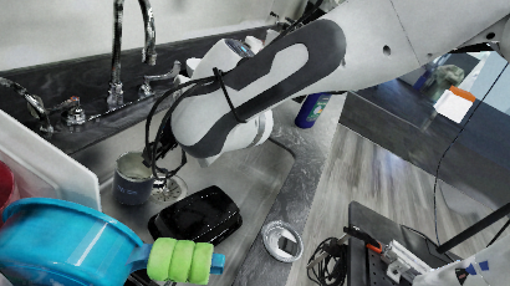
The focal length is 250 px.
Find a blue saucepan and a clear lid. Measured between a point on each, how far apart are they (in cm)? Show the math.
Blue saucepan: pixel (34, 239), depth ≈ 17.5 cm
Clear lid: pixel (287, 244), depth ≈ 50.0 cm
Difference in the image plane ≈ 24.4 cm
Depth difference = 50.0 - 17.5 = 32.5 cm
Distance = √(difference in the image plane² + depth difference²) = √(24.4² + 32.5²) = 40.6 cm
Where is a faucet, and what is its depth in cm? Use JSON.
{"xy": [149, 23], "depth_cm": 41.1}
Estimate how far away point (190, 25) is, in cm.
83.9
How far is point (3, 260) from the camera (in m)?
0.170
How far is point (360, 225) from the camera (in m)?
0.732
